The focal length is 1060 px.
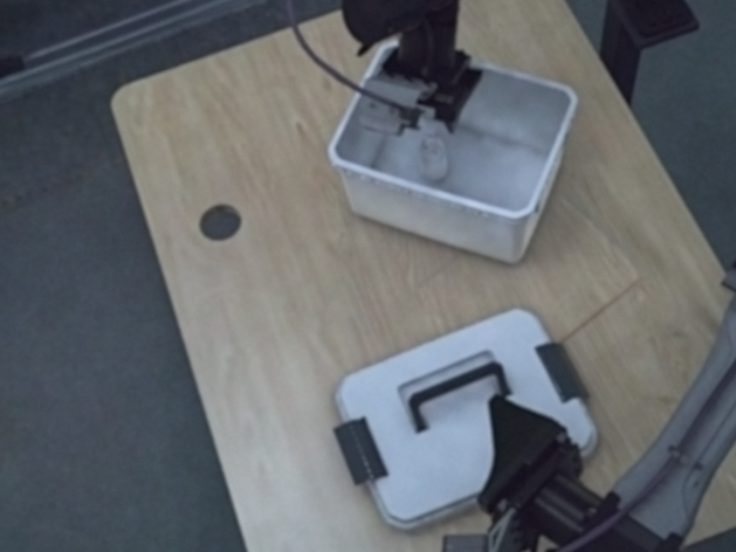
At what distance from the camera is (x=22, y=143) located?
2.146 meters

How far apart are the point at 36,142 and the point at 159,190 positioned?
3.094 ft

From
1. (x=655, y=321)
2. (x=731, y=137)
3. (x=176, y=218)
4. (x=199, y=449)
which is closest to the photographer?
(x=655, y=321)

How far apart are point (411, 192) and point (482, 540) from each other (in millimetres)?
407

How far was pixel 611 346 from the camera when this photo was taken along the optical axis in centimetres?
115.7

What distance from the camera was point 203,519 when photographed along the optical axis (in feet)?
5.722

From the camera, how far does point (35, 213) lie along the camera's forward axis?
81.24 inches

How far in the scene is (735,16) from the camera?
6.875 ft

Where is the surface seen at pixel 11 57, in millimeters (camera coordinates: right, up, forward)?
(-761, 465, 2255)

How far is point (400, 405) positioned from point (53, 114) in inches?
52.71

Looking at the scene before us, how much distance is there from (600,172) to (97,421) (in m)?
1.027

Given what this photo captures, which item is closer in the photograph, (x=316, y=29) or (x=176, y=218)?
(x=176, y=218)

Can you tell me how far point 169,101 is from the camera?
54.07 inches

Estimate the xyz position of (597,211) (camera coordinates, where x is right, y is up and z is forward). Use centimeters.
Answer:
(26.7, 7.6, 123.5)

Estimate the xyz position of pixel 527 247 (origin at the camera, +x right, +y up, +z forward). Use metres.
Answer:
(0.184, 0.033, 1.223)

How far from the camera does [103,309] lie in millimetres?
1948

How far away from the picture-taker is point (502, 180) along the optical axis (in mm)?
1261

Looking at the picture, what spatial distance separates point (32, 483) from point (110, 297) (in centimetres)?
36.5

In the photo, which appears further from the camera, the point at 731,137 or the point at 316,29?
the point at 731,137

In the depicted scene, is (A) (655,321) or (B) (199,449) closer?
(A) (655,321)

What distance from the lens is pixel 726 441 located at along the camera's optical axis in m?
0.757

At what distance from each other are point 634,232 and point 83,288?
3.715ft

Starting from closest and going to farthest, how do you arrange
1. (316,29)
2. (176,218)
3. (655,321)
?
(655,321)
(176,218)
(316,29)
